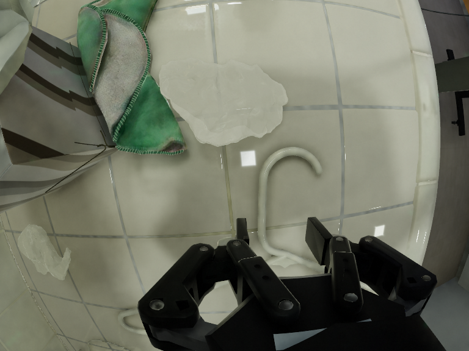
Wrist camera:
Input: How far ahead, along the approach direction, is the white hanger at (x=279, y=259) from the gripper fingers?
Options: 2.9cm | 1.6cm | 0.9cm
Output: 2.9cm
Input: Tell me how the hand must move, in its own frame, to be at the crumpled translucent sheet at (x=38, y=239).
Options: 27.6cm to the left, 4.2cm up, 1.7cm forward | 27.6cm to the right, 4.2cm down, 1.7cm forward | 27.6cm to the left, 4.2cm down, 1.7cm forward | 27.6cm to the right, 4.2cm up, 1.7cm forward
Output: 27.6cm to the left, 4.2cm down, 1.7cm forward
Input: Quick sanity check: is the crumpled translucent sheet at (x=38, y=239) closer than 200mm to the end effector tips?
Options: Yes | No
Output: No
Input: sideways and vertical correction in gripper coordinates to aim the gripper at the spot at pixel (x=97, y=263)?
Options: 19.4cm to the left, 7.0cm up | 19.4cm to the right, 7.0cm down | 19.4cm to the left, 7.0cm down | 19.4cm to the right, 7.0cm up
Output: 19.4cm to the left, 7.0cm down
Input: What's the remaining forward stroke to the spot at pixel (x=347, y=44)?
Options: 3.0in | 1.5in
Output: 1.5in
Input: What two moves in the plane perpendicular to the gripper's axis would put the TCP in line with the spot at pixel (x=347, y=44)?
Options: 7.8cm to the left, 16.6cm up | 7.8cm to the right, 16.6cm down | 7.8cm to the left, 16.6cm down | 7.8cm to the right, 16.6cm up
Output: 7.8cm to the right, 16.6cm up
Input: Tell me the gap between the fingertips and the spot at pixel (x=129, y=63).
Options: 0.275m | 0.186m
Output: 0.186m
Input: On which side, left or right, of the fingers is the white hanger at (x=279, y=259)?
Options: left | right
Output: right
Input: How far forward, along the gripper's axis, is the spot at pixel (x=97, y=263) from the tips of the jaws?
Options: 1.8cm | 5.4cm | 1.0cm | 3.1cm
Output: 3.1cm
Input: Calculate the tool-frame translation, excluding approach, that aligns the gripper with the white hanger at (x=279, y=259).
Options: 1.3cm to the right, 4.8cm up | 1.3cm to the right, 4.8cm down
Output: 1.3cm to the right, 4.8cm down
